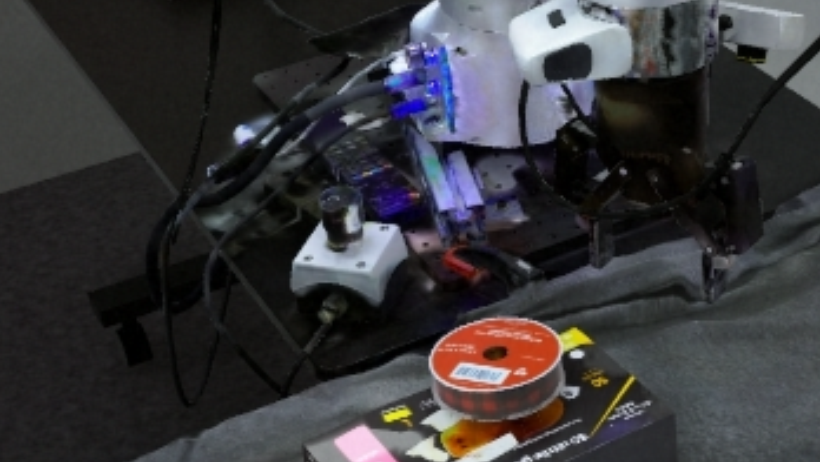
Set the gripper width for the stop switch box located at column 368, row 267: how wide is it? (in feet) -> 0.3 ft
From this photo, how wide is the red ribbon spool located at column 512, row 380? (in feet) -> 0.3 ft, roughly.
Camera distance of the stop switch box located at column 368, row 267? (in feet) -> It's roughly 4.5 ft from the lens.
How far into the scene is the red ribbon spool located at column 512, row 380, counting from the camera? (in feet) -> Roughly 3.9 ft from the viewpoint.
